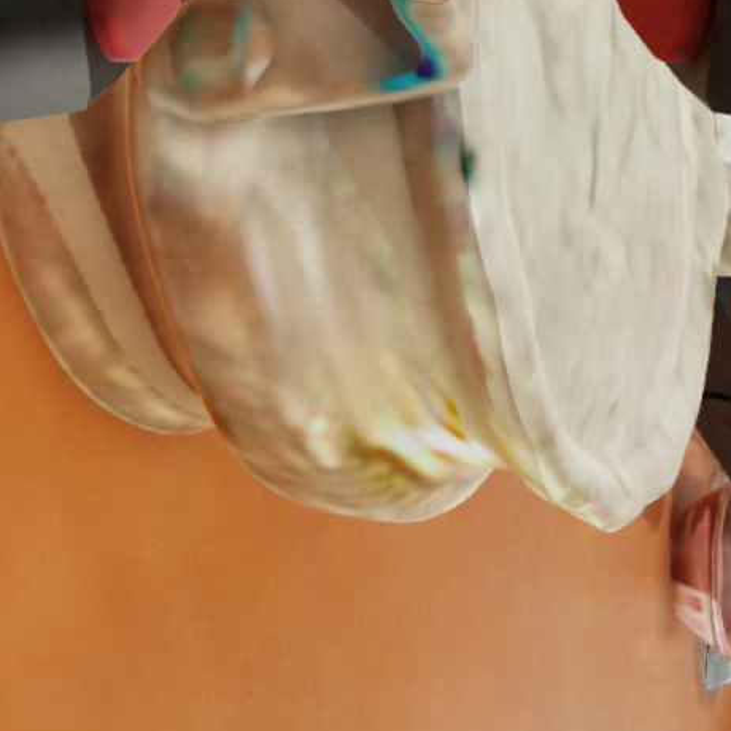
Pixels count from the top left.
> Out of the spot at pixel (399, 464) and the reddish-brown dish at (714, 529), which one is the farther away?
reddish-brown dish at (714, 529)
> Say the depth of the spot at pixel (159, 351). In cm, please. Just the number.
27.4
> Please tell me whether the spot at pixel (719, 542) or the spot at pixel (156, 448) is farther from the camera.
spot at pixel (719, 542)
